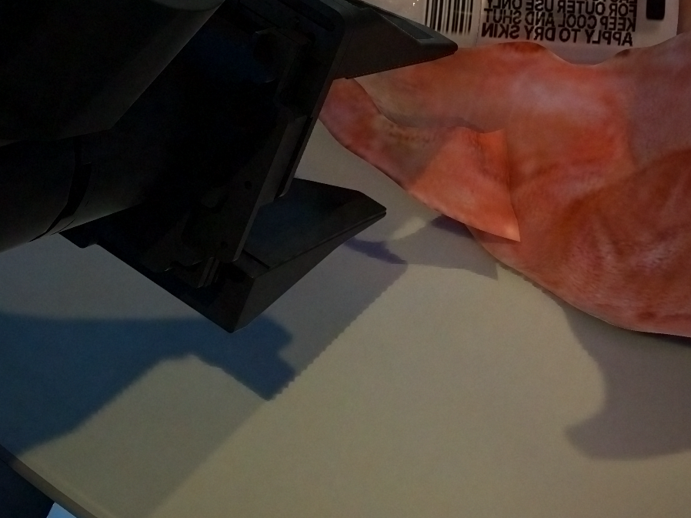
Camera distance of the spot at pixel [612, 79]? In centimeters, please. Number only.
80.9
Along the viewing direction, how far away is the spot at pixel [613, 471]? In centimeters, please. Number only.
80.3
What's the length of the vector from the spot at pixel [613, 471] to the spot at pixel [612, 79]? In centimeters, please. Number only.
13.1
What distance is the spot at pixel [445, 305] from the camera at? In centimeters, please. Number only.
82.8
